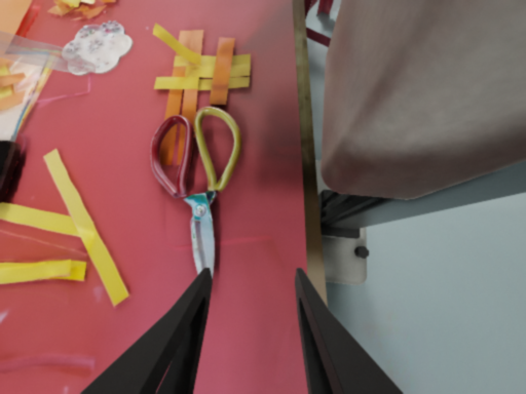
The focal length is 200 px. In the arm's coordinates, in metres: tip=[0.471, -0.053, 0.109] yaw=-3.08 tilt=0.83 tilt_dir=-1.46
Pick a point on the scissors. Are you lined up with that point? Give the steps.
Scissors: pixel (200, 223)
Spot straight below the gripper: (261, 262)
Gap right in the image: about -0.064 m
Gap up in the image: about 0.040 m
Image right, in the arm's axes = (cos(yaw), sin(yaw)) = (cos(-3.08), sin(-3.08)) = (-0.998, -0.062)
Image up, in the arm's axes = (-sin(yaw), cos(yaw)) = (0.062, -0.998)
Move = gap right * image right + gap up * image up = -0.064 * (-0.998, -0.062) + 0.040 * (0.062, -0.998) = (0.066, -0.036) m
New position = tip + move = (0.471, -0.053) + (0.066, -0.036) = (0.537, -0.089) m
Distance to move = sqrt(0.066^2 + (-0.036)^2) = 0.075 m
Lined up (within 0.02 m)? 0.075 >= 0.02, so no
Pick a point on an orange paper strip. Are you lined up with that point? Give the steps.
Orange paper strip: pixel (220, 79)
Spot straight below the gripper: (261, 262)
Gap right in the image: about -0.056 m
Gap up in the image: about 0.231 m
Image right, in the arm's axes = (cos(yaw), sin(yaw)) = (cos(-3.08), sin(-3.08)) = (-0.998, -0.062)
Image up, in the arm's axes = (-sin(yaw), cos(yaw)) = (0.062, -0.998)
Move = gap right * image right + gap up * image up = -0.056 * (-0.998, -0.062) + 0.231 * (0.062, -0.998) = (0.070, -0.227) m
New position = tip + move = (0.471, -0.053) + (0.070, -0.227) = (0.541, -0.280) m
Distance to move = sqrt(0.070^2 + (-0.227)^2) = 0.238 m
Lined up (within 0.02 m)? 0.238 >= 0.02, so no
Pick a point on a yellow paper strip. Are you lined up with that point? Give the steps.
Yellow paper strip: pixel (10, 213)
Spot straight below the gripper: (261, 262)
Gap right in the image: about -0.297 m
Gap up in the image: about 0.052 m
Image right, in the arm's axes = (cos(yaw), sin(yaw)) = (cos(-3.08), sin(-3.08)) = (-0.998, -0.062)
Image up, in the arm's axes = (-sin(yaw), cos(yaw)) = (0.062, -0.998)
Move = gap right * image right + gap up * image up = -0.297 * (-0.998, -0.062) + 0.052 * (0.062, -0.998) = (0.300, -0.033) m
New position = tip + move = (0.471, -0.053) + (0.300, -0.033) = (0.771, -0.086) m
Distance to move = sqrt(0.300^2 + (-0.033)^2) = 0.302 m
Lined up (within 0.02 m)? 0.302 >= 0.02, so no
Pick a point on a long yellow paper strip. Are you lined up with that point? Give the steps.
Long yellow paper strip: pixel (65, 190)
Spot straight below the gripper: (261, 262)
Gap right in the image: about -0.236 m
Gap up in the image: about 0.081 m
Image right, in the arm's axes = (cos(yaw), sin(yaw)) = (cos(-3.08), sin(-3.08)) = (-0.998, -0.062)
Image up, in the arm's axes = (-sin(yaw), cos(yaw)) = (0.062, -0.998)
Move = gap right * image right + gap up * image up = -0.236 * (-0.998, -0.062) + 0.081 * (0.062, -0.998) = (0.241, -0.066) m
New position = tip + move = (0.471, -0.053) + (0.241, -0.066) = (0.712, -0.119) m
Distance to move = sqrt(0.241^2 + (-0.066)^2) = 0.250 m
Lined up (within 0.02 m)? 0.250 >= 0.02, so no
